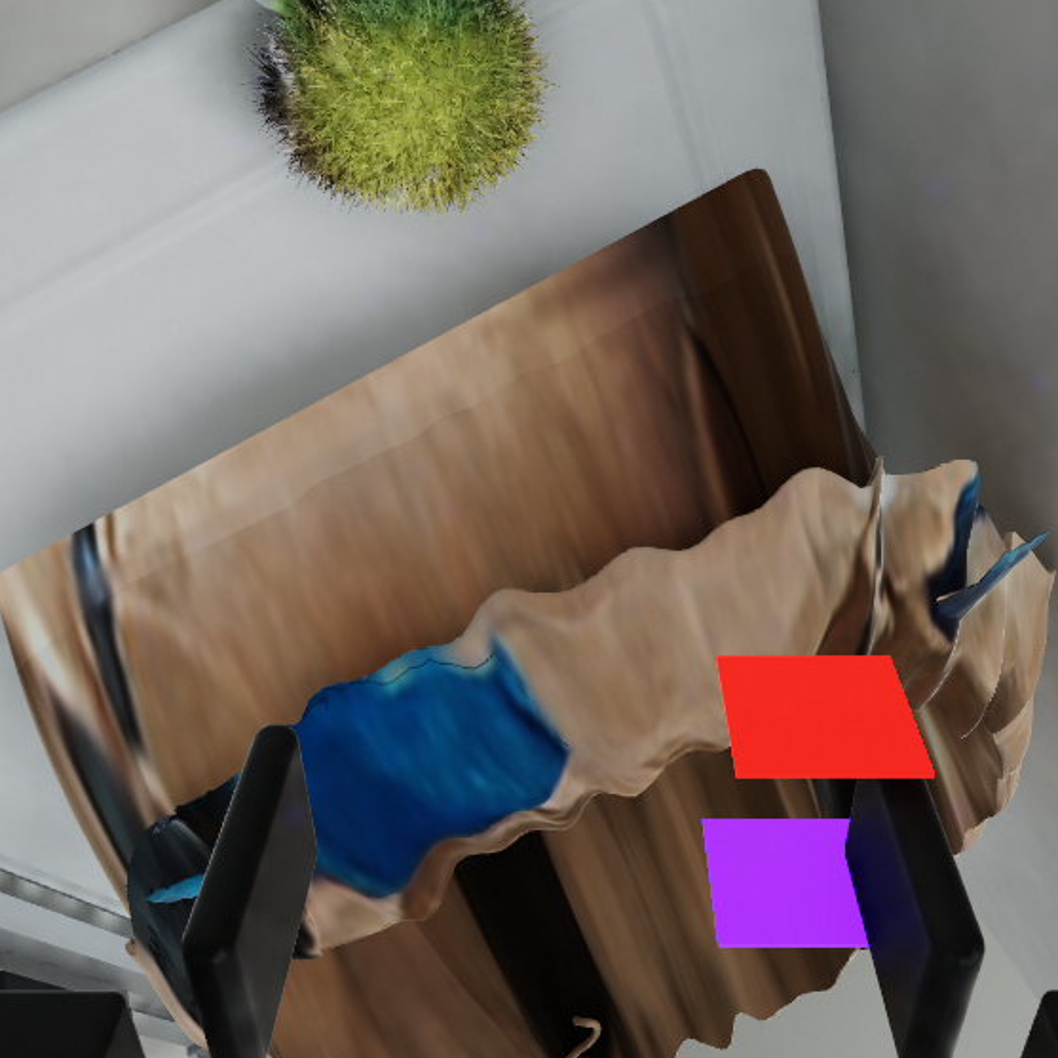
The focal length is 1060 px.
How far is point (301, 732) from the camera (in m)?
0.20
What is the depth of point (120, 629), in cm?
23.6
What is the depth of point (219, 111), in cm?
20.2
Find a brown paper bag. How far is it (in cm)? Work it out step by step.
Pixel: (432, 384)
Edges: (4, 624), (782, 210)
Apparent size = sqrt((782 - 4)**2 + (624 - 210)**2) = 881 px
Physical size ~ 20.9 cm
Distance from the camera = focal length * physical size / apparent size = 1060 * 20.9 / 881 = 25.1 cm
